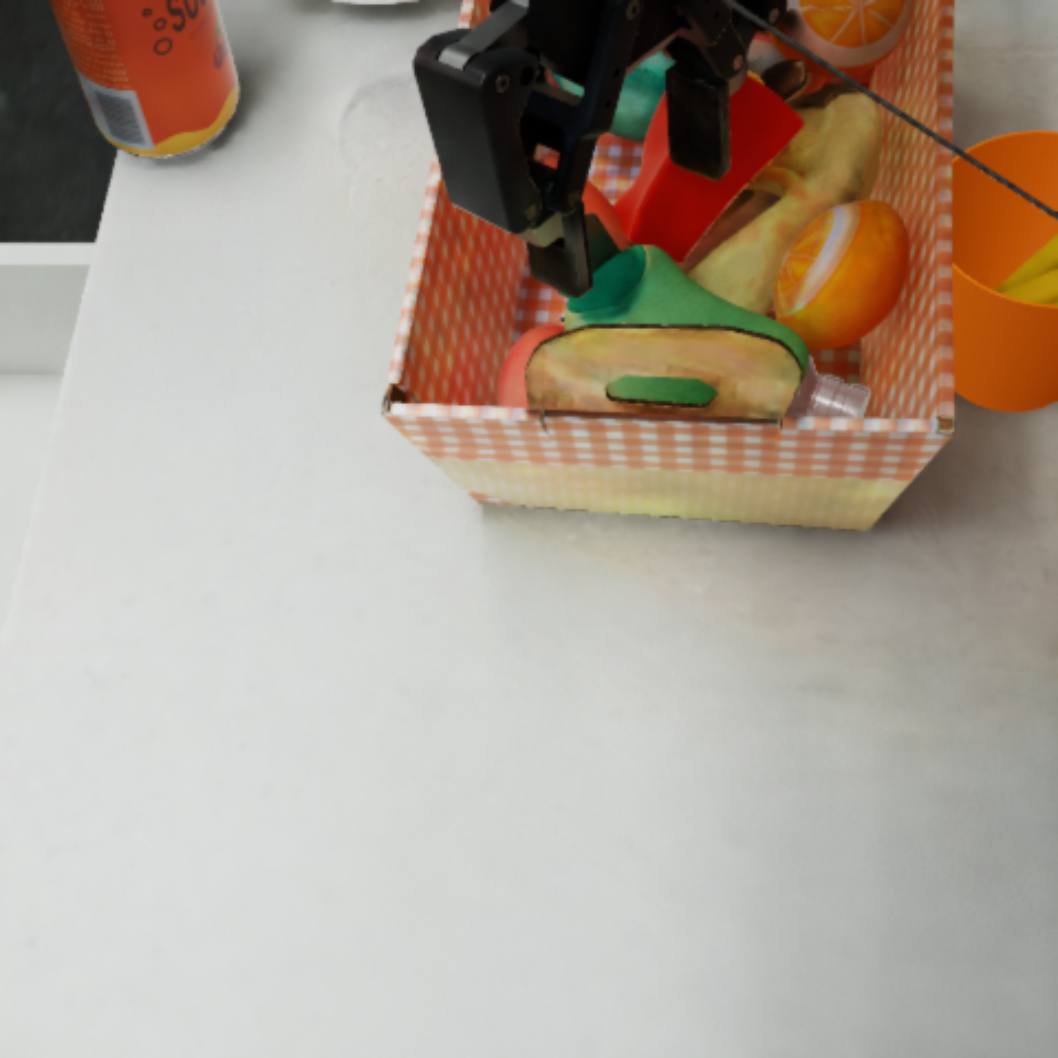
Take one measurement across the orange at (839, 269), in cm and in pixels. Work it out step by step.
Real span ≈ 4.2 cm
Opposite edges: (801, 231), (887, 317)
Span in pixels = √((887 − 801)² + (317 − 231)²) = 122 px
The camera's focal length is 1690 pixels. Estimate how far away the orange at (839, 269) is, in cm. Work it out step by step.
Distance from the camera = focal length × real span / span in pixels = 1690 × 4.2 / 122 = 58.2 cm
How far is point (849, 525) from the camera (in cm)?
60.4
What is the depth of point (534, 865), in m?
0.564
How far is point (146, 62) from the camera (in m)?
0.688
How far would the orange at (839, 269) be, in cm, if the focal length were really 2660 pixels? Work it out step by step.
Distance from the camera = focal length × real span / span in pixels = 2660 × 4.2 / 122 = 91.6 cm
